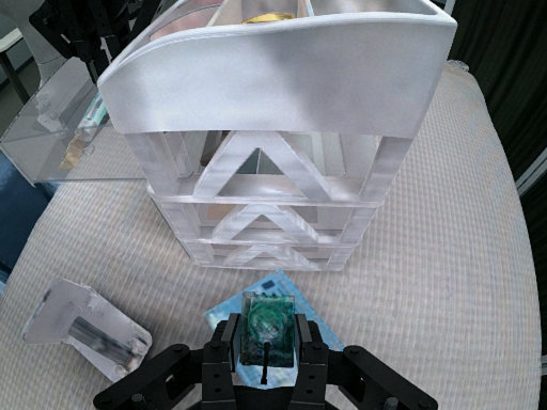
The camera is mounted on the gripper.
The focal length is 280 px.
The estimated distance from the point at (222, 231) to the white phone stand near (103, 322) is 17.1 cm.
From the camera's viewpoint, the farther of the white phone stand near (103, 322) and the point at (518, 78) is the point at (518, 78).
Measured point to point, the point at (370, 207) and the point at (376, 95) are 8.6 cm apart.
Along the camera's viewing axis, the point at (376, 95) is 9.9 cm out.
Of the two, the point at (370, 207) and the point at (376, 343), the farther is the point at (376, 343).
